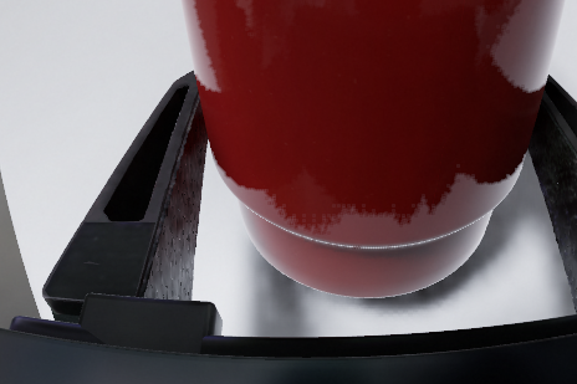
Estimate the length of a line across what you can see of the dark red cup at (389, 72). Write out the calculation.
Real size ≈ 6.2 cm
Edge pixels: (194, 72), (548, 72)
Apparent size = 548 - 194 = 354 px
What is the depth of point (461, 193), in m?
0.08
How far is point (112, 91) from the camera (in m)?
0.17
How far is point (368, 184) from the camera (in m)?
0.08
